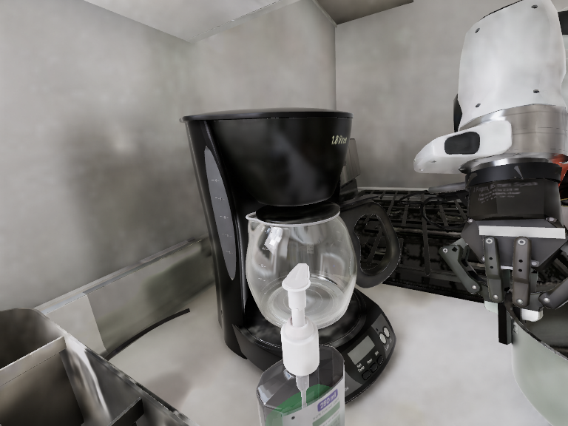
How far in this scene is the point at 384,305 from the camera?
0.406 metres

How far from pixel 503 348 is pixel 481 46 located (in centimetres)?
36.0

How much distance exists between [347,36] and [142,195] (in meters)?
1.190

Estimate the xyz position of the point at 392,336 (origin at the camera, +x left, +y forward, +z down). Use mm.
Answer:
(-141, 316, 161)

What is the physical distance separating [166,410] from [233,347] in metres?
0.231

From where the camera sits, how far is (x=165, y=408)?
121mm

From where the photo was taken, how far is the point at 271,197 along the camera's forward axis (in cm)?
26.6

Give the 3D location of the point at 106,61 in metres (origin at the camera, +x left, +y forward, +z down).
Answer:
(0.251, 0.343, -0.213)

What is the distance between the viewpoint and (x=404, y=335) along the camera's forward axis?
34.1 cm

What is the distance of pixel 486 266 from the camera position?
25.6cm

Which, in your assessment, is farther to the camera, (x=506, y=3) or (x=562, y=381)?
(x=506, y=3)

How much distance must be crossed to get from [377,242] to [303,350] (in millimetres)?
459

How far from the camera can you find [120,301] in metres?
0.363

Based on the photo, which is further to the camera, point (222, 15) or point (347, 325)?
point (222, 15)

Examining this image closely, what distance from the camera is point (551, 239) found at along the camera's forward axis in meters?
0.225

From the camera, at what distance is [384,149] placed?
3.846 ft

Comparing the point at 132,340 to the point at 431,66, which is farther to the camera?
the point at 431,66
